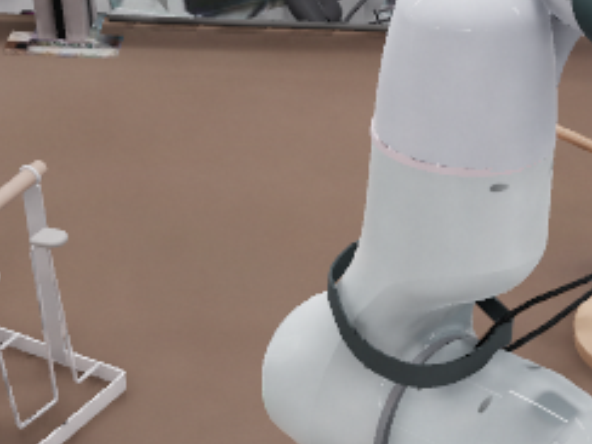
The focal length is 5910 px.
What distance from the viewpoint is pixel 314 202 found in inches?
177.26

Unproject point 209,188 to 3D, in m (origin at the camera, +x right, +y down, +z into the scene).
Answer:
(-0.066, -0.026, 4.532)

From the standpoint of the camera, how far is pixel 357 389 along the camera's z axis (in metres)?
3.604

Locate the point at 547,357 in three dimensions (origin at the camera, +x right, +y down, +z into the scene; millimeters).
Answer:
(183, 99, 4305)

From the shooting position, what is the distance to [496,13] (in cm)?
348.0

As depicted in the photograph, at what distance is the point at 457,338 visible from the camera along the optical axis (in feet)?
11.863

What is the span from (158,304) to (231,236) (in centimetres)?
10.0

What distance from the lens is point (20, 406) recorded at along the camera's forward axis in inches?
169.77

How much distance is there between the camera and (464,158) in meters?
3.500

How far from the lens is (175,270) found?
444.2 cm

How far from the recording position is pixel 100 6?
4.791 metres

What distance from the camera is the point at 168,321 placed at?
4.387 meters

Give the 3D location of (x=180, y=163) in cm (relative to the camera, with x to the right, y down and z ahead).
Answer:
(-8.9, -4.5, 456.4)
